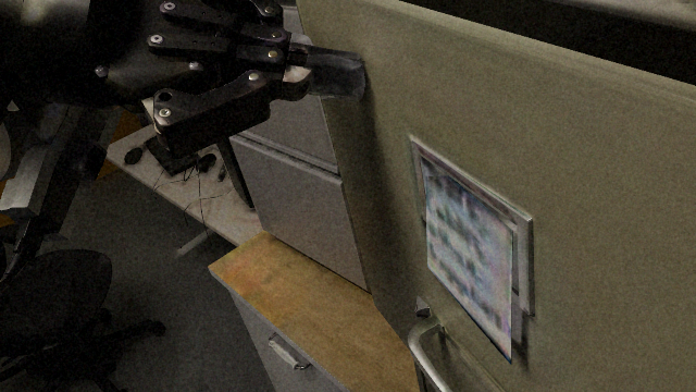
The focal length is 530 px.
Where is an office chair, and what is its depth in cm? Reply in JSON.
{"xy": [70, 333], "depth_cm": 192.7}
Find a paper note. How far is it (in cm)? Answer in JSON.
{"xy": [464, 237], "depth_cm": 25.5}
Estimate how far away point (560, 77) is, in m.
0.158
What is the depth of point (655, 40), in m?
0.492
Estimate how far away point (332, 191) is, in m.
0.983
